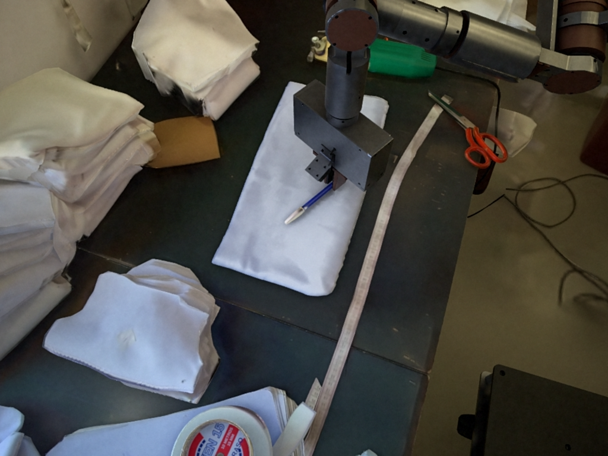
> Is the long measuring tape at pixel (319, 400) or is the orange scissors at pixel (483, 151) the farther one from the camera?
orange scissors
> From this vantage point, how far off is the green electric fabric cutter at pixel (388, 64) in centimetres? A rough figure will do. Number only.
87
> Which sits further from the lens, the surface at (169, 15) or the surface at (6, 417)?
surface at (169, 15)
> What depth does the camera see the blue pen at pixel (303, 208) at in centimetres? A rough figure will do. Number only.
73
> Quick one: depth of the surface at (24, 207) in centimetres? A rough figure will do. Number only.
60
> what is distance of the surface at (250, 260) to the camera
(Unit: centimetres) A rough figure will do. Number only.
71
